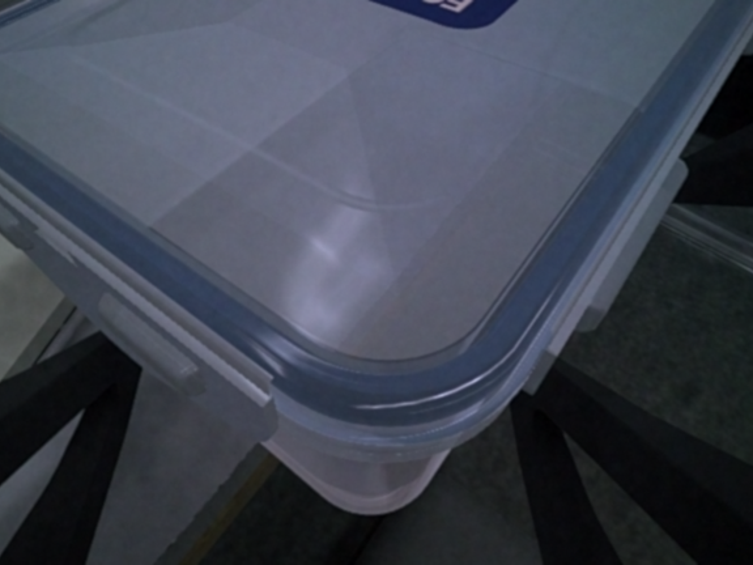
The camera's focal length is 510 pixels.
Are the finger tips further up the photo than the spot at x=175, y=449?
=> yes
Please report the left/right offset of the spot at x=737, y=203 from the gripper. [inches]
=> right: 4.6 in
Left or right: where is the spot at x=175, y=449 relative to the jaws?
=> left
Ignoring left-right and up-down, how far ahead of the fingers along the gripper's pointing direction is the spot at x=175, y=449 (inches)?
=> ~0.5 in
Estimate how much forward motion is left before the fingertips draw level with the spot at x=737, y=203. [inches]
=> ~1.9 in
